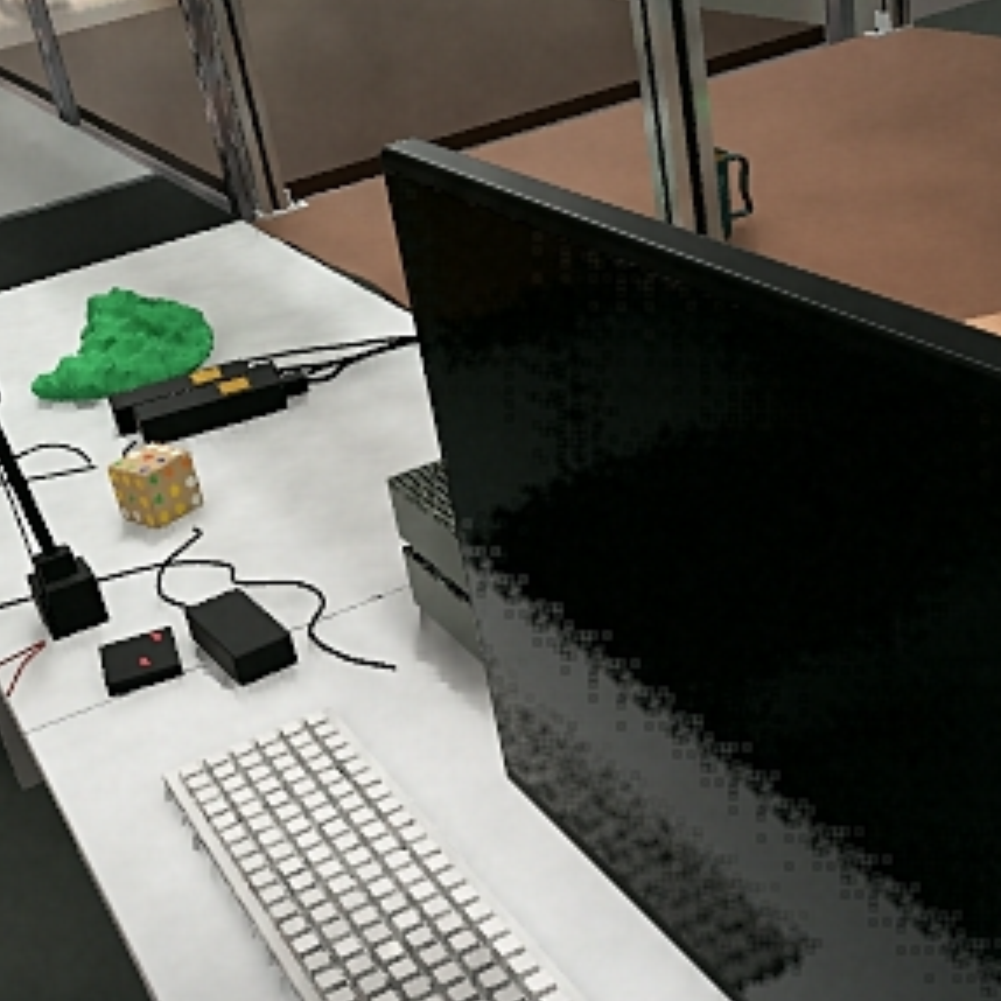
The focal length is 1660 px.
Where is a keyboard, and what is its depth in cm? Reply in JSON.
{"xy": [432, 995], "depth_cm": 91.5}
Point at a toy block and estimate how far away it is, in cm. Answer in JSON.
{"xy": [145, 498], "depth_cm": 154.1}
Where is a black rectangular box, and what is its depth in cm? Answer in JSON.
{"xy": [211, 628], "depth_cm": 130.5}
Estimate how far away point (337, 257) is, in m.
2.21
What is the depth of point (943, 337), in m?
0.42
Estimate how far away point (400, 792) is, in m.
1.09
